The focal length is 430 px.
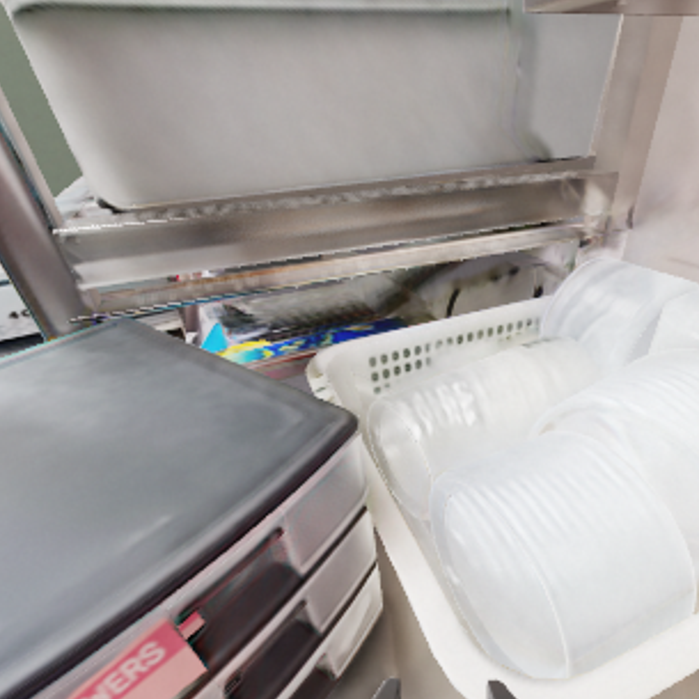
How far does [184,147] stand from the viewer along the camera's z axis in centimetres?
33.6

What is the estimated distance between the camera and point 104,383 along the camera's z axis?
9.98 inches

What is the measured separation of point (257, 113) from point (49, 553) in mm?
299

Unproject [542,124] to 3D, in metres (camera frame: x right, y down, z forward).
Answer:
(0.177, -0.192, 0.400)

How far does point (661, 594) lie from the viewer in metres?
0.15

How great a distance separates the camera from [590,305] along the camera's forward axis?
0.34 m

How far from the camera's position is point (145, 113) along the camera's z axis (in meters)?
0.32

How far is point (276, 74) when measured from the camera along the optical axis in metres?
0.33

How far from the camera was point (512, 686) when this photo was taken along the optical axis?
125 millimetres

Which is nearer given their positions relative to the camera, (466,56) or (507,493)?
(507,493)

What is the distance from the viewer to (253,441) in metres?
0.19

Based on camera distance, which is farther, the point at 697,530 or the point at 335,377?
the point at 335,377

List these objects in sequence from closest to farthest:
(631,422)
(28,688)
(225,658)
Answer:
(28,688) → (225,658) → (631,422)

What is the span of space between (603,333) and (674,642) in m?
0.25

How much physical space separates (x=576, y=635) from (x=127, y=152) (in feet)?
1.24

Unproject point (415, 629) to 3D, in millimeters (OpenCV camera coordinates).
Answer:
(45, 184, 250)

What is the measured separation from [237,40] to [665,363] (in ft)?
1.10

